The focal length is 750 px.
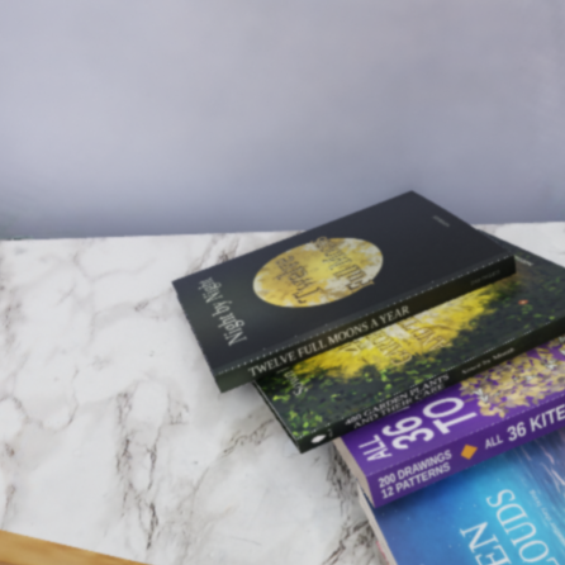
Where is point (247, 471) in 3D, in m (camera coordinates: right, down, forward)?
(-0.022, 0.122, 0.486)

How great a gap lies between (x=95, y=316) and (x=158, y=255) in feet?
0.258

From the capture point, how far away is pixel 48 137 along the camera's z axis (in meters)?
0.656

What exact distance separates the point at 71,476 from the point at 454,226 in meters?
0.323

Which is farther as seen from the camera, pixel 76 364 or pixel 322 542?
pixel 76 364

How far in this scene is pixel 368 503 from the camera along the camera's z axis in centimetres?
41.0

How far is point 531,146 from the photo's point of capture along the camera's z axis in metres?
0.612

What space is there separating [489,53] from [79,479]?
1.381 feet

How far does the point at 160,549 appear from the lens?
45.7 cm

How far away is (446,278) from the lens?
0.501 m

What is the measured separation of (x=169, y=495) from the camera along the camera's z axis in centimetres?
48.2

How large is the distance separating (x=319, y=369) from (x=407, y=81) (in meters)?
0.249

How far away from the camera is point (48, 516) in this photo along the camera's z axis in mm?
485

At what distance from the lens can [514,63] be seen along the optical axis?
0.564 m

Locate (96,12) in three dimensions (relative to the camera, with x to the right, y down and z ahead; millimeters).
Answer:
(-139, -203, 568)

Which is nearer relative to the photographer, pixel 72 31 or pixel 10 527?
pixel 10 527

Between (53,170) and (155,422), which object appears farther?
(53,170)
